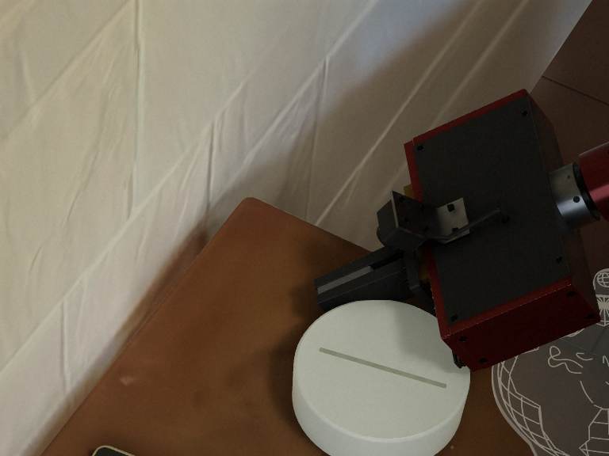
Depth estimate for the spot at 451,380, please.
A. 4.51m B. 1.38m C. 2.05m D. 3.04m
B. 1.38m
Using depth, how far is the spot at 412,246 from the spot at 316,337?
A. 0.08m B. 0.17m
A. 0.08m
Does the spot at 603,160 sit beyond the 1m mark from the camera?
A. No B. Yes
B. Yes
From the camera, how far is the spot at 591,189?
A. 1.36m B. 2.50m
A. 1.36m
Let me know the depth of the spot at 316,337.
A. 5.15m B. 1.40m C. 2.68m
B. 1.40m
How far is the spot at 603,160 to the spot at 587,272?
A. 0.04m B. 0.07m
B. 0.07m
